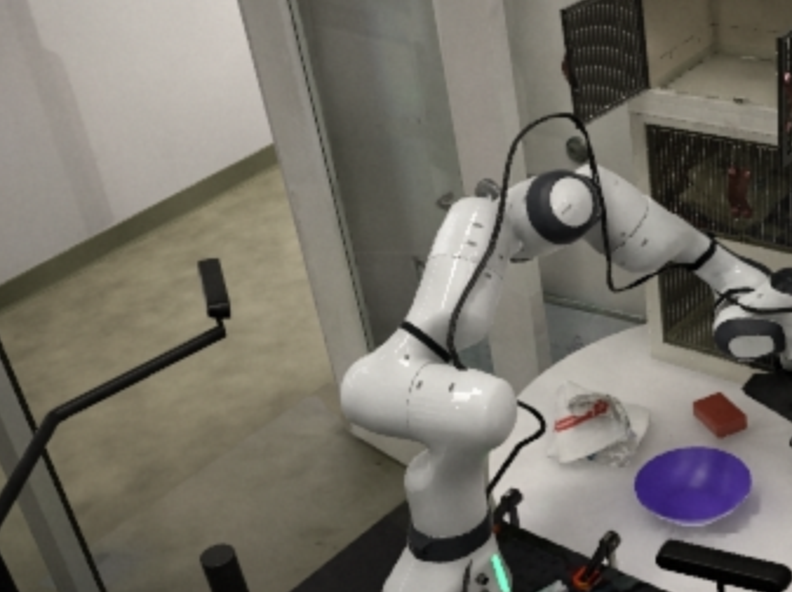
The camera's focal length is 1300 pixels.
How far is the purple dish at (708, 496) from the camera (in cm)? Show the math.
True span ≈ 20.0 cm
Opposite edges: (634, 486), (751, 486)
Span in pixels = 751 - 634 = 117 px
Depth = focal length * true span / span in pixels = 1300 * 20.0 / 117 = 222.2 cm
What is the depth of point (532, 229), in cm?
181.4
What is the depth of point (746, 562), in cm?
159.0
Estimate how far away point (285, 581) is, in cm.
336.8
